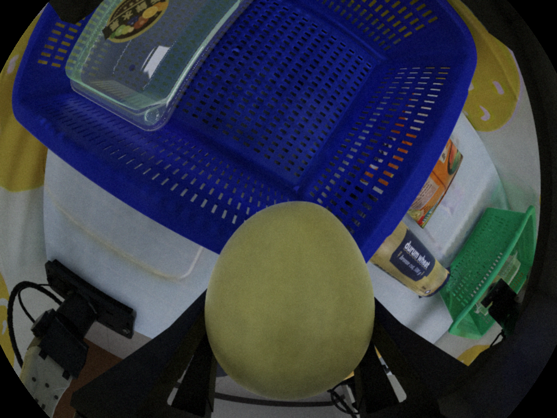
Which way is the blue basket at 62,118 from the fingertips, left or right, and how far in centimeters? Left: 16.7 centimeters.
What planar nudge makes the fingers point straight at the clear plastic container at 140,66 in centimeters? Left: 9.9 centimeters, up: 11.7 centimeters.
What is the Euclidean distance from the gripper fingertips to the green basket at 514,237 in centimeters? 37.0 centimeters.
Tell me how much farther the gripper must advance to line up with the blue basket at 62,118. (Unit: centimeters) 5.0 centimeters.
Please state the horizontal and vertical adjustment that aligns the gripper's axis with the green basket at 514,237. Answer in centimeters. Right: 36.0 centimeters, down: 4.3 centimeters.
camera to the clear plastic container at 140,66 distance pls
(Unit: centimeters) 10.2 centimeters.
